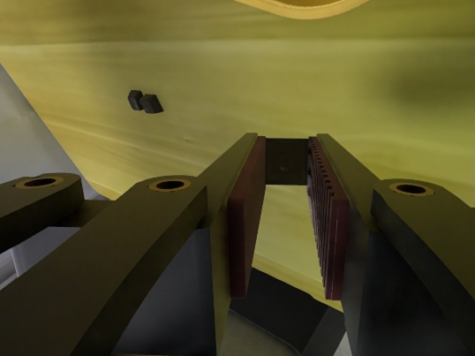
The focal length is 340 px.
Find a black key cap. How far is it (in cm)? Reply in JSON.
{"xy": [151, 106], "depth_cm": 31.9}
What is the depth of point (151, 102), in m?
0.32
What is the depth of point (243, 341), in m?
0.49
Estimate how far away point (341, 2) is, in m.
0.10
